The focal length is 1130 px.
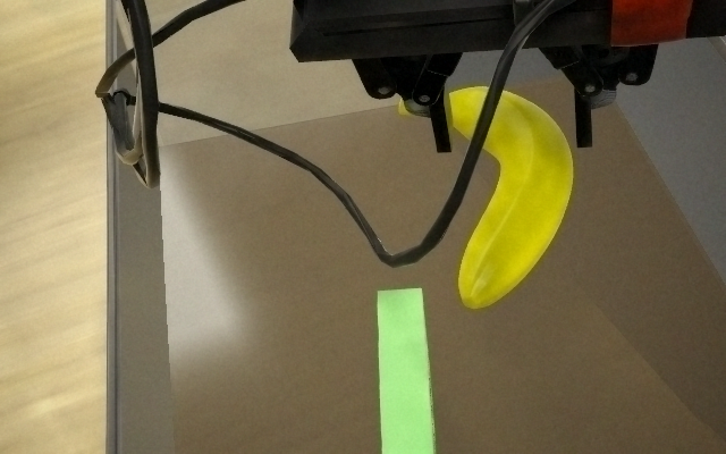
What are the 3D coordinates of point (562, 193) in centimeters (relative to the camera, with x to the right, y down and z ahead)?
(10.0, -1.7, 56.7)

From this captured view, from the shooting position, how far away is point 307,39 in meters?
0.373

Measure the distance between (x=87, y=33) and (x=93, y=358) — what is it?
293 mm

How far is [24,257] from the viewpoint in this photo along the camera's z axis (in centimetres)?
61.2

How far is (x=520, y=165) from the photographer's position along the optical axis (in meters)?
0.575

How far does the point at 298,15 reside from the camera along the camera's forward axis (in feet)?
1.232

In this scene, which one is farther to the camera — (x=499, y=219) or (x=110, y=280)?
(x=499, y=219)

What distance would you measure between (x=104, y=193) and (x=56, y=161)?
0.047m

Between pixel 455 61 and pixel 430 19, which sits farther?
pixel 455 61

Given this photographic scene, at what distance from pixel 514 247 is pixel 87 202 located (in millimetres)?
251

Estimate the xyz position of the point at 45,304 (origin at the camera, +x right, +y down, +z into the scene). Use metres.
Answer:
(-0.165, 0.040, 0.585)

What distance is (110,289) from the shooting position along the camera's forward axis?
425 millimetres

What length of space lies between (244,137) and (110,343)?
13.0 cm

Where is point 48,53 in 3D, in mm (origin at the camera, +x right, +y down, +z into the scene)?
(-211, -116, 753)

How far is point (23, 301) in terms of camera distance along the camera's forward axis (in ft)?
1.930

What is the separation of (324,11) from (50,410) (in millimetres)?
266

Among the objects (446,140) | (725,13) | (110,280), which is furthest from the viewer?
(446,140)

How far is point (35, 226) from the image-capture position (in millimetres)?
630

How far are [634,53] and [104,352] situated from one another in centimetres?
29.0

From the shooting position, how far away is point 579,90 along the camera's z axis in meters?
0.502

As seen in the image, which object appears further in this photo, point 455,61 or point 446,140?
point 446,140

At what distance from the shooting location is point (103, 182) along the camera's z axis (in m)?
0.652

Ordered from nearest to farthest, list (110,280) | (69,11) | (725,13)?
(725,13), (110,280), (69,11)
